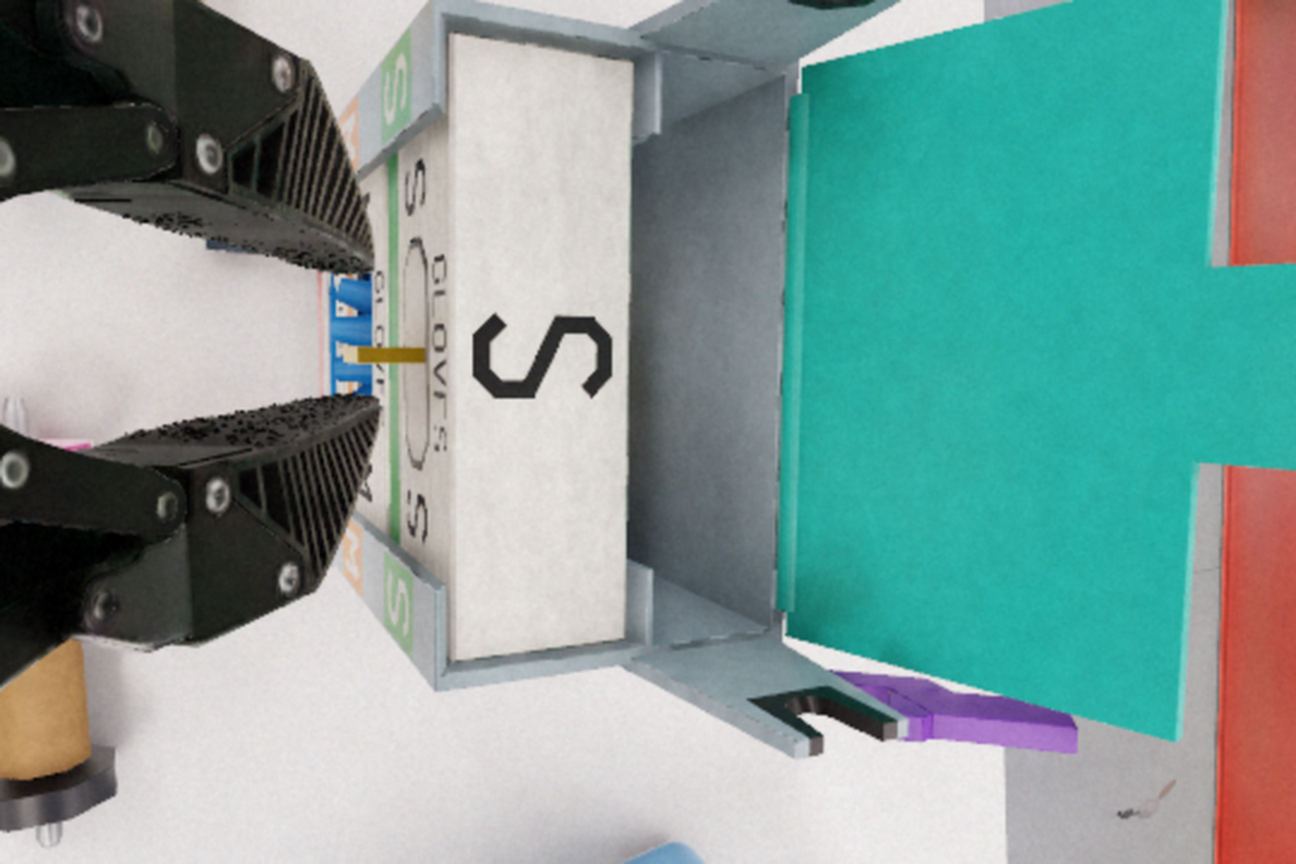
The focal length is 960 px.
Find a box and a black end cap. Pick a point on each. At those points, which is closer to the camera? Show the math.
Box: pixel (562, 234), depth ~ 22.2 cm
Black end cap: pixel (6, 800), depth ~ 34.6 cm
Compare the depths: 22.2 < 34.6
Answer: box
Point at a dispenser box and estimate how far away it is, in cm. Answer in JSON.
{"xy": [987, 435], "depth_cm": 20.8}
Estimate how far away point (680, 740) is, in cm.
52.8
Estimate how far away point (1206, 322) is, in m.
0.177
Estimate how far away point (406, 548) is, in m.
0.256
